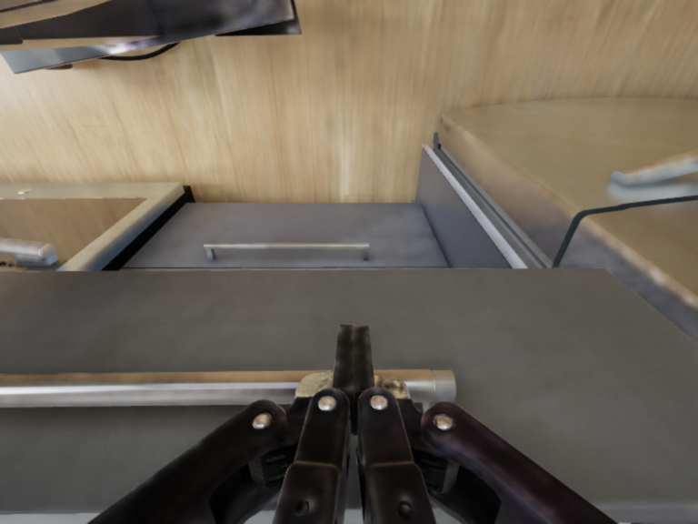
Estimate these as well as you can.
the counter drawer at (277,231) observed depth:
29.7 inches
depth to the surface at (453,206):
24.5 inches
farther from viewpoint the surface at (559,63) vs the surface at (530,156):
the surface at (559,63)
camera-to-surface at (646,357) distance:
7.1 inches
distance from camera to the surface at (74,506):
4.7 inches
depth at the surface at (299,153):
34.6 inches
